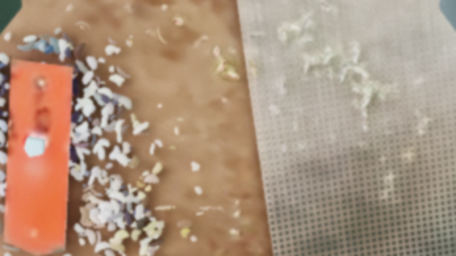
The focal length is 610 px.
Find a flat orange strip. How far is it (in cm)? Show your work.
Position in the image: (28, 197)
Edge pixels: (34, 254), (42, 63)
Size in the image = √((42 - 34)² + (254 - 63)²) = 191 px
Physical size ≈ 11.1 cm
Depth = focal length × physical size / size in the image = 610 × 11.1 / 191 = 35.5 cm
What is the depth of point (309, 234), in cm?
36.2
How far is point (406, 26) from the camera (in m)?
0.351
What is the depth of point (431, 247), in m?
0.369
